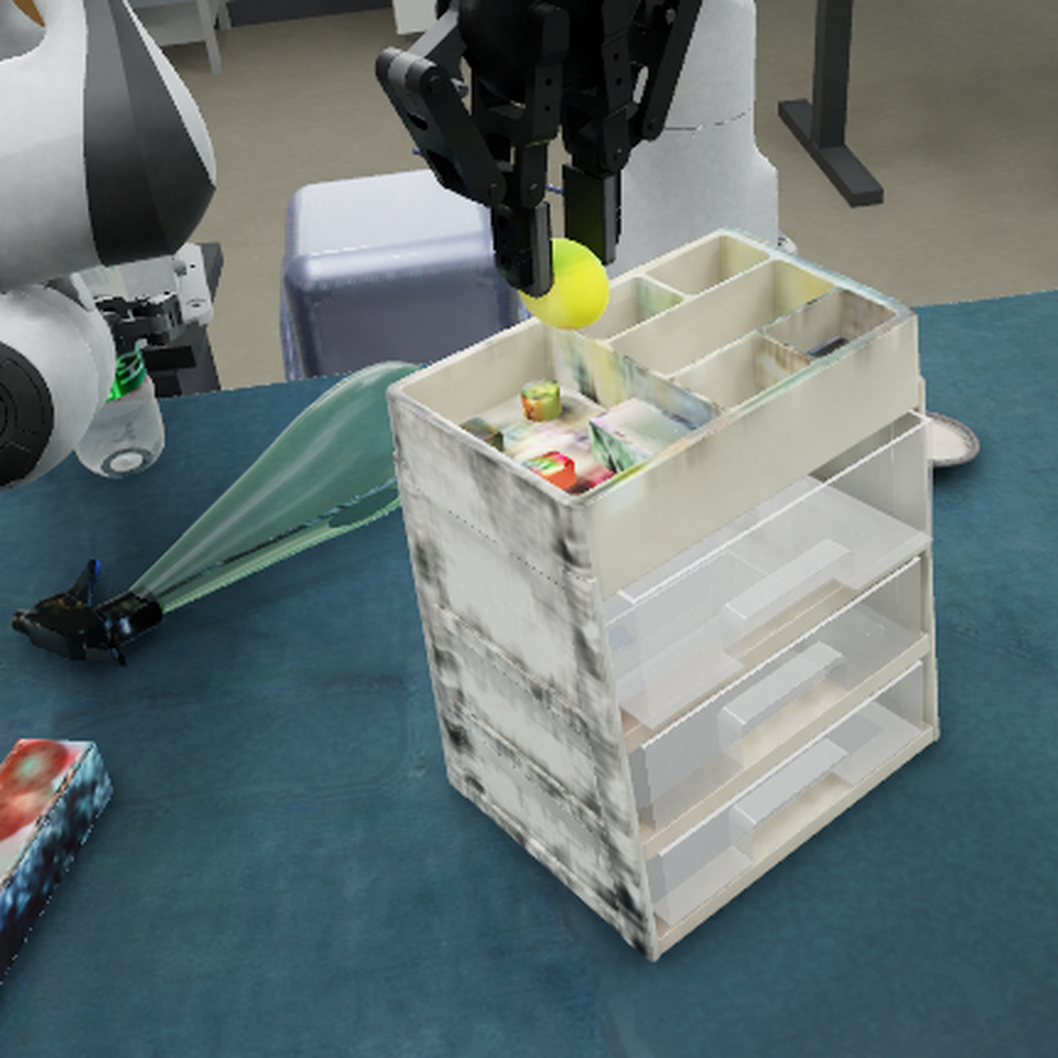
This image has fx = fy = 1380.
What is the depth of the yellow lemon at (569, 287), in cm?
52.6
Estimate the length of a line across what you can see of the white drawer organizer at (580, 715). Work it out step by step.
True size ≈ 29.9 cm
Edges: (635, 270), (741, 891)
Apparent size = sqrt((741 - 635)^2 + (891 - 270)^2) = 630 px
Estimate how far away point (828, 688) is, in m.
0.67
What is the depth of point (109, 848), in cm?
72.1
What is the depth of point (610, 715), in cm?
55.7
